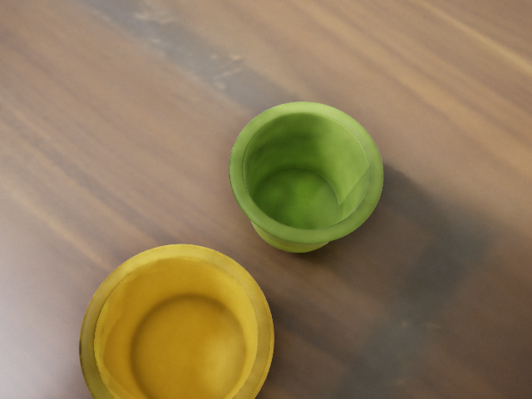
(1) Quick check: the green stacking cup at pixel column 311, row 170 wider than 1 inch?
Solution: yes
